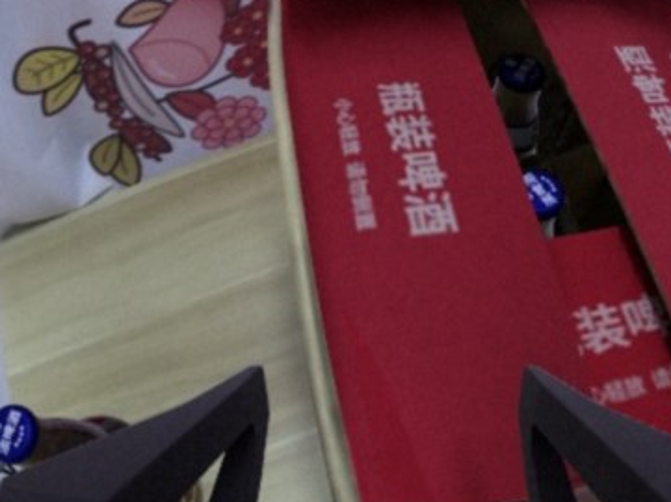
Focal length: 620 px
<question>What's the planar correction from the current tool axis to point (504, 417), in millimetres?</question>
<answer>36 millimetres right, 43 millimetres down</answer>
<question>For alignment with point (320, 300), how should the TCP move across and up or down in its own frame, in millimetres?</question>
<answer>27 millimetres left, 17 millimetres down</answer>
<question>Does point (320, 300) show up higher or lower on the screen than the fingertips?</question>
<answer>higher</answer>
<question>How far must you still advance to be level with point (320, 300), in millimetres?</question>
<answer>75 millimetres</answer>
